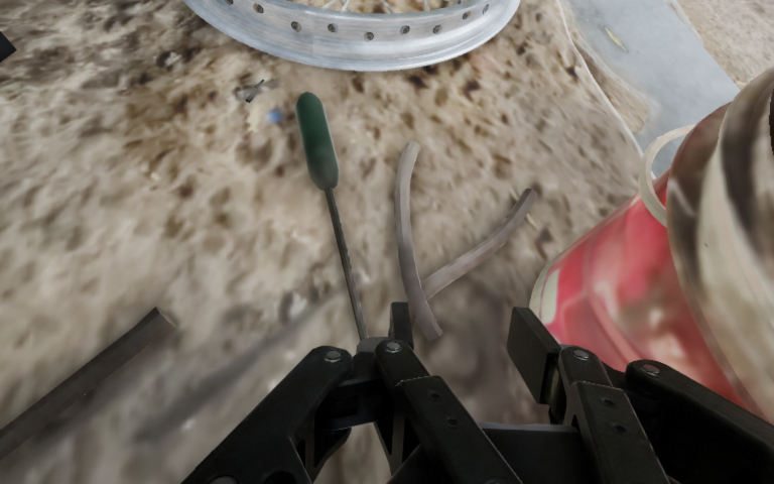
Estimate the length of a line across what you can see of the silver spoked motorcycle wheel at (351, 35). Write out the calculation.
Real size ≈ 5.3 cm
Endpoints: (351, 11), (351, 70)
Size in the image = 70 − 11 = 59 px
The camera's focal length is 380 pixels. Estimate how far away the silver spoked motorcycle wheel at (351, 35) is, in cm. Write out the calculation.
Depth = focal length × real size ÷ size in the image = 380 × 5.3 ÷ 59 = 34.1 cm
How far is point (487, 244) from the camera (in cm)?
29.7
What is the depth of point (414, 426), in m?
0.084
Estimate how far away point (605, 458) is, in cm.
7.2
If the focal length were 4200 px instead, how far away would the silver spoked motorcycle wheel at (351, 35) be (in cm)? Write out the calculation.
Depth = focal length × real size ÷ size in the image = 4200 × 5.3 ÷ 59 = 377.3 cm
